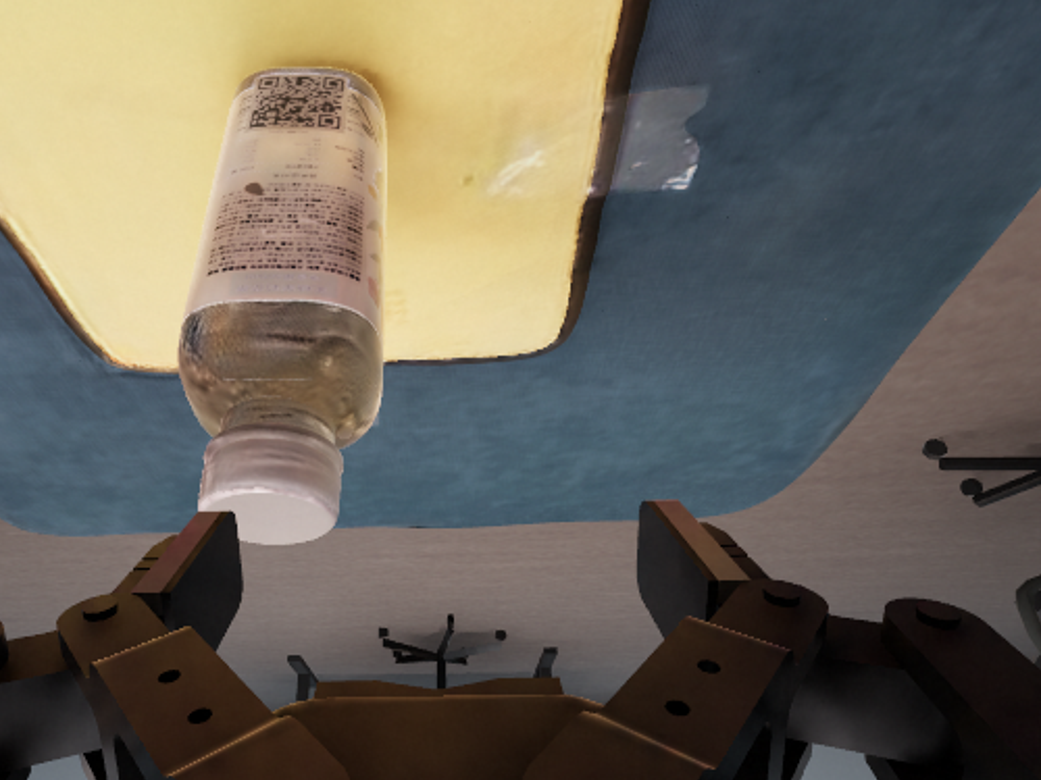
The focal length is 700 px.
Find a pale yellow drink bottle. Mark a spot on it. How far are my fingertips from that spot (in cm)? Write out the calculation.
Where the fingertips would meet: at (437, 535), depth ≈ 15.5 cm
Pale yellow drink bottle: at (290, 132), depth ≈ 24.3 cm
Forward = object depth - fingertip depth = 24.3 - 15.5 = 8.8 cm
Right of the fingertips ≈ -4.9 cm
Down from the fingertips ≈ -12.4 cm
Total distance = sqrt(forward^2 + right^2 + down^2) = sqrt(8.8^2 + (-4.9)^2 + (-12.4)^2) = 16.0 cm
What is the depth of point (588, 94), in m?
0.28
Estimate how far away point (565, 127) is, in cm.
29.8
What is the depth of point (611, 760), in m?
0.06
